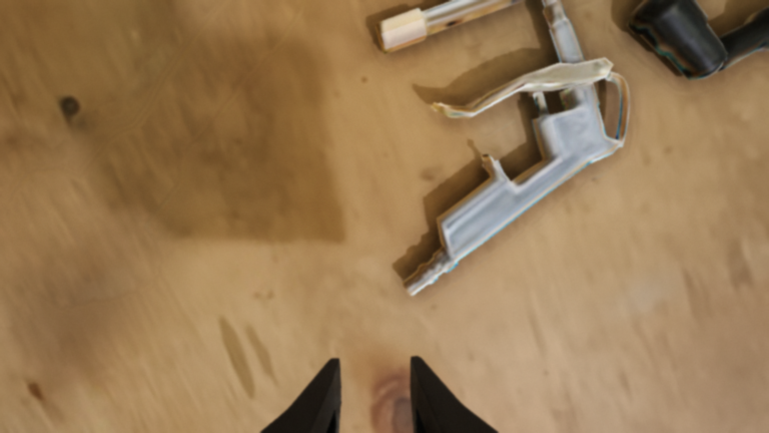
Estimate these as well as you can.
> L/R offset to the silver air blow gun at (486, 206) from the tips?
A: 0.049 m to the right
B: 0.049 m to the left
A
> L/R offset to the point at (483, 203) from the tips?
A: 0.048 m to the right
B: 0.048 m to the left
A
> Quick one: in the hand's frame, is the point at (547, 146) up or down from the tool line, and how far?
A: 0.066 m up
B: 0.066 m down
A
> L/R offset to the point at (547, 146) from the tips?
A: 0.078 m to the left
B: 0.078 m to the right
B
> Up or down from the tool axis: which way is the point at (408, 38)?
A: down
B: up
B
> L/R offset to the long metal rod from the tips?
0.014 m to the right
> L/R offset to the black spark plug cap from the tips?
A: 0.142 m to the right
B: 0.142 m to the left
A
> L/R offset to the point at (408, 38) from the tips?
0.015 m to the right
